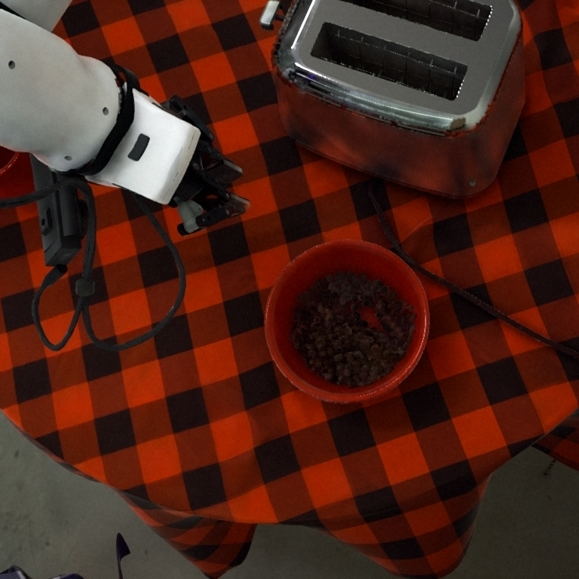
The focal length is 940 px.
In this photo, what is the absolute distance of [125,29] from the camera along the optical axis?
109.0cm

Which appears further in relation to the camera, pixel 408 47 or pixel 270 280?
pixel 270 280

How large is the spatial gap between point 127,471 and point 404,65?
495mm

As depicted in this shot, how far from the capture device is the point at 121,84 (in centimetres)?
69.4

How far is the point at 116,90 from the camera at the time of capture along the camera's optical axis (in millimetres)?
685

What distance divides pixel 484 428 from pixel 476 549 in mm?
761

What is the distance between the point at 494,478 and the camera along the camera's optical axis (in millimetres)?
1634

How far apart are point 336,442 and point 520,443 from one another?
0.596ft

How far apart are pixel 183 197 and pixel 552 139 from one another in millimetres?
418

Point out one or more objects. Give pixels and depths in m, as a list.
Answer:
- red bowl [405,289]: 0.928 m
- power cord [467,295]: 0.948 m

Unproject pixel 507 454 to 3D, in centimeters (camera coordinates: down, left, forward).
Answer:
(16.3, -21.4, 92.0)

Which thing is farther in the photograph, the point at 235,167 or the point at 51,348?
the point at 235,167

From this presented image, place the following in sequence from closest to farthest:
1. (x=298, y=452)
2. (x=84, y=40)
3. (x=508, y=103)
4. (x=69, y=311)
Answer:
(x=508, y=103) < (x=298, y=452) < (x=69, y=311) < (x=84, y=40)

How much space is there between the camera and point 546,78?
3.270 ft

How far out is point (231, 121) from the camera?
104.4 centimetres

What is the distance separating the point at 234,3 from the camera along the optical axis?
107.6cm

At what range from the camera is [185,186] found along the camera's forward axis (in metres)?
0.791

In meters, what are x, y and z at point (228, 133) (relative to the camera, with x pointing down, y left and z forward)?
(-0.174, 0.068, 1.041)
